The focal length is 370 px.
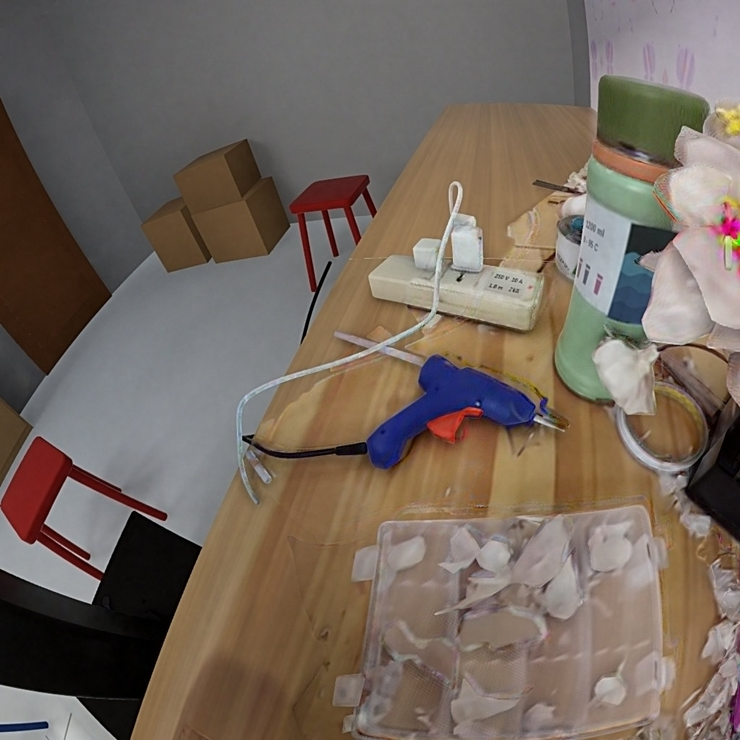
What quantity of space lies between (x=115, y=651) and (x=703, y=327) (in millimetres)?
724

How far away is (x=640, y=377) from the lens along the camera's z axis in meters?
0.17

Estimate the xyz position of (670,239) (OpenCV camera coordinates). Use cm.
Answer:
(16.5, -7.2, 14.4)

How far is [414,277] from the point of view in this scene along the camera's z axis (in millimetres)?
362

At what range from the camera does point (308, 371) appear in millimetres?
293

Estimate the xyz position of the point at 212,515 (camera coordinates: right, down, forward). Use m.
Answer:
(-0.525, 0.485, 1.072)

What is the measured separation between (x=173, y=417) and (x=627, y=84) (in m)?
1.67

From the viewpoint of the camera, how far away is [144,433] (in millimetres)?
1391

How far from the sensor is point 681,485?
0.626ft

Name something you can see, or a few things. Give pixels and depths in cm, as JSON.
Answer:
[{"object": "petal", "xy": [544, 557], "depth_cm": 18.0}, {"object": "white power strip", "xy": [465, 274], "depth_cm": 34.9}, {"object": "blue hot glue gun", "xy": [480, 394], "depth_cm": 26.2}]

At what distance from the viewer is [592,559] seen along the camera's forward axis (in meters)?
0.18

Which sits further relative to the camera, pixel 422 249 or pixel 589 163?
pixel 422 249

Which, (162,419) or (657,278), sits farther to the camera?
(162,419)

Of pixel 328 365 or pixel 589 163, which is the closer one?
pixel 589 163

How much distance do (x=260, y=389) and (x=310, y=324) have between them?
135.6 cm

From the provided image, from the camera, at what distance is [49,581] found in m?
0.95

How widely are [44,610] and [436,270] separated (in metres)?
0.64

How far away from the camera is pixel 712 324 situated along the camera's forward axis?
6.7 centimetres
